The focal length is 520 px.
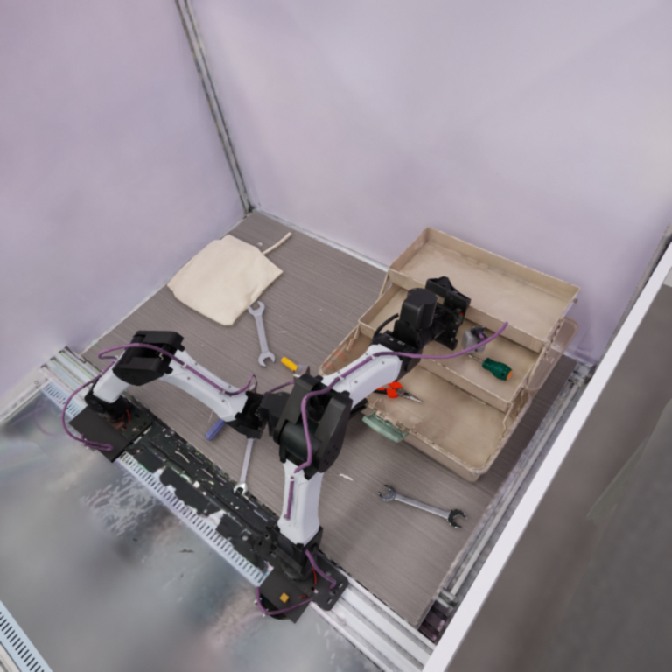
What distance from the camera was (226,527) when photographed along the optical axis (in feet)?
3.663

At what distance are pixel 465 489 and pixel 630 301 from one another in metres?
0.509

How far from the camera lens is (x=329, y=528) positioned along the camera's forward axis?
3.572ft

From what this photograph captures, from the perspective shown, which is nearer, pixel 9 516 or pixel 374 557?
pixel 374 557

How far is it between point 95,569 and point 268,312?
0.741 metres

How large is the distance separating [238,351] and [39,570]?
2.156ft

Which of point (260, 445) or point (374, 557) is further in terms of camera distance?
point (260, 445)

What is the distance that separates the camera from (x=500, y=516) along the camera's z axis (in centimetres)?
107.8

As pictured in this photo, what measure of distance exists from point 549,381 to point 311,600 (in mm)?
719

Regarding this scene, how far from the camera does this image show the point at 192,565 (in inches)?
42.65

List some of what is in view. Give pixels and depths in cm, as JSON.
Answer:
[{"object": "large grey wrench", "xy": [258, 319], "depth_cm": 144.9}, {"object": "beige cloth bag", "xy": [232, 259], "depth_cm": 160.5}, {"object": "silver wrench", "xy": [436, 510], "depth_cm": 107.8}]

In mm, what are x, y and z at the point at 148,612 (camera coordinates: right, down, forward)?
(-375, 551, 1039)

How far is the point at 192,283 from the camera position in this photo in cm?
156.2

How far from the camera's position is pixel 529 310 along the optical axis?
44.47 inches

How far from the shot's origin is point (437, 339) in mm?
1122

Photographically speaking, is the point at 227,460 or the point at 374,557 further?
the point at 227,460

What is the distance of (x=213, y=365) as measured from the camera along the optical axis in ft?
4.540

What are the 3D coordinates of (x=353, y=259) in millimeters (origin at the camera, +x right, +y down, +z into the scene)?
(51, -229, 1556)
